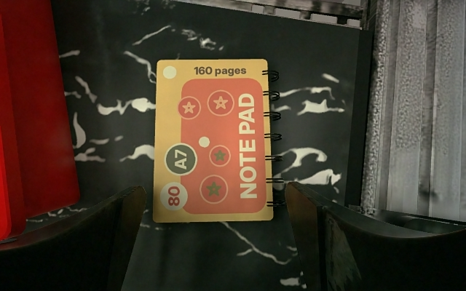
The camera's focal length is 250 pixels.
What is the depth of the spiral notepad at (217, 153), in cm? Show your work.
Real size ≈ 10.7 cm
Edge pixels: (217, 59), (218, 221)
Size in pixels = √((218 − 217)² + (221 − 59)²) = 162 px
Distance from the camera = focal length × real size / size in pixels = 250 × 10.7 / 162 = 16.5 cm
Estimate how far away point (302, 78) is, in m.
0.181
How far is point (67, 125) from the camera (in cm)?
16.9
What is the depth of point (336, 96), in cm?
17.9
